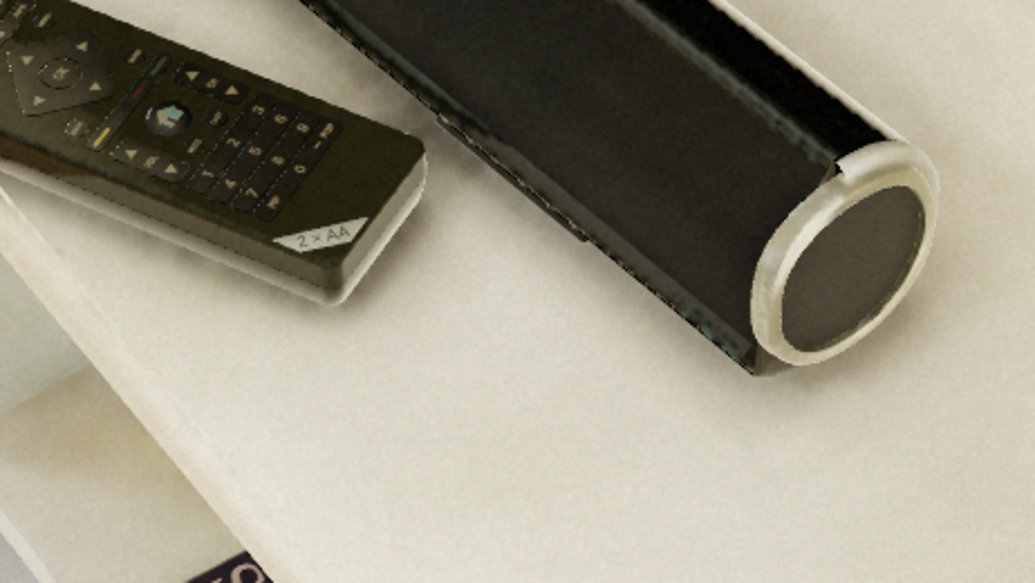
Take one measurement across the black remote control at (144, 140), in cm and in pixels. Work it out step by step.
Real size ≈ 5.7 cm
Endpoints: (114, 218), (183, 45)
Apparent size = √((183 − 114)² + (218 − 45)²) = 186 px
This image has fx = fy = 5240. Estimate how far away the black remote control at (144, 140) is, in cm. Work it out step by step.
Distance from the camera = focal length × real size / apparent size = 5240 × 5.7 / 186 = 160.6 cm
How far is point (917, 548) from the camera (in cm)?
141.9
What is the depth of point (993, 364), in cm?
146.1
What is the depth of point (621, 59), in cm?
144.8
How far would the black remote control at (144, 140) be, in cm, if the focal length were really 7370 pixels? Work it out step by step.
Distance from the camera = focal length × real size / apparent size = 7370 × 5.7 / 186 = 225.9 cm
